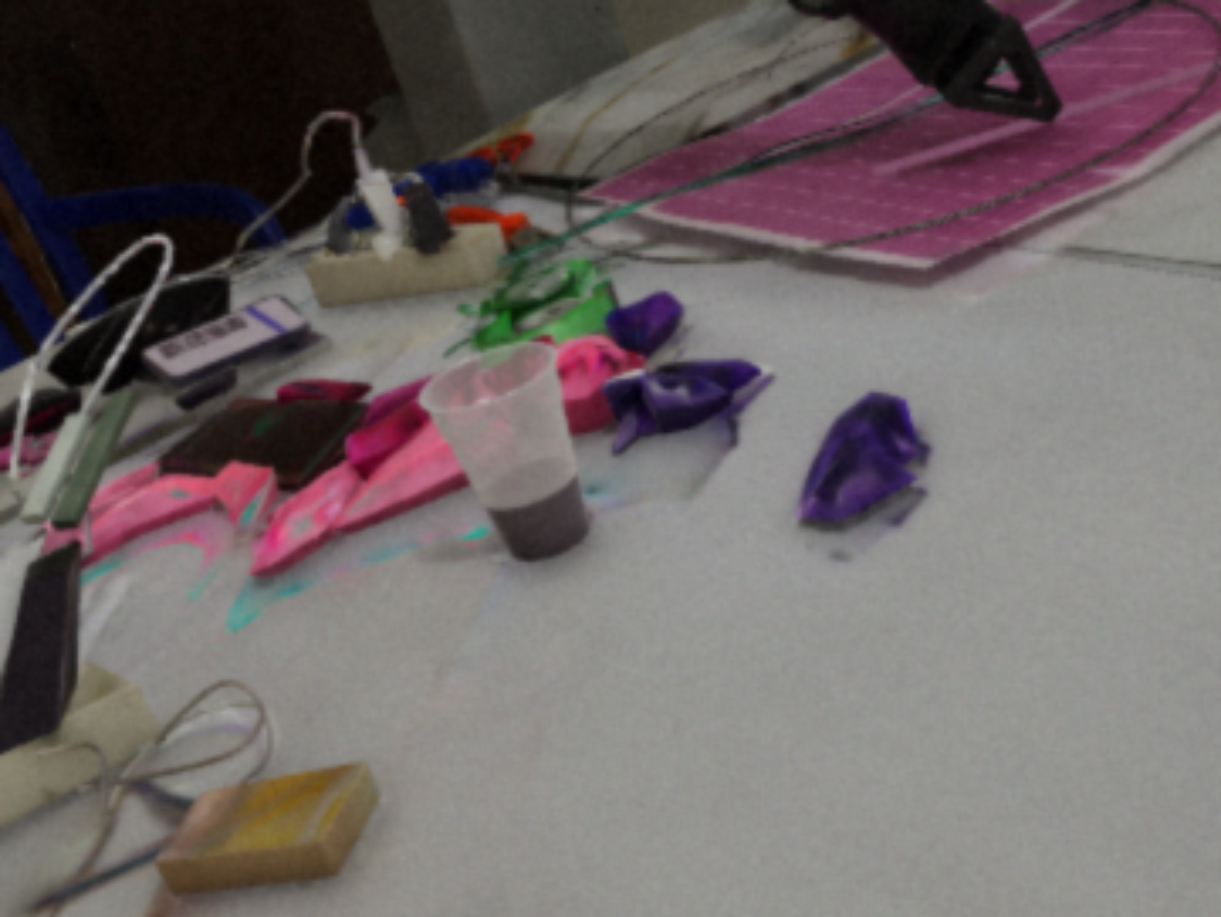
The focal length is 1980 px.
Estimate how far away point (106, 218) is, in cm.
255.1
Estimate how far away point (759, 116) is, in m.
1.605
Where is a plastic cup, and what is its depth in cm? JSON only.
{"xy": [495, 414], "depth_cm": 96.8}
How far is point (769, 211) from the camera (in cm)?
135.1
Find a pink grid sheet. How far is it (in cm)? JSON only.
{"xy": [830, 181], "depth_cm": 137.5}
